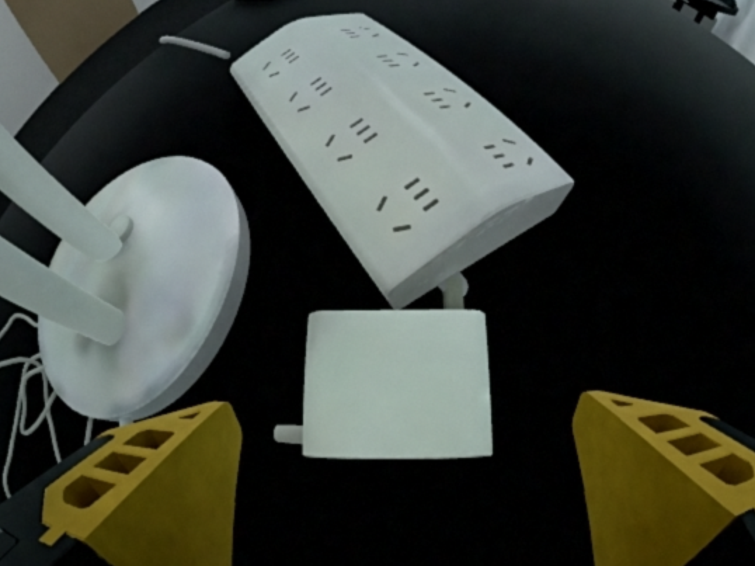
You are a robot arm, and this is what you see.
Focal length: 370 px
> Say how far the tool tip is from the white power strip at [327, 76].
0.171 m
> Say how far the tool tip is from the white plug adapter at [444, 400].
0.027 m
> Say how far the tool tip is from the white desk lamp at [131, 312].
0.145 m
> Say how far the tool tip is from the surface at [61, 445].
0.208 m
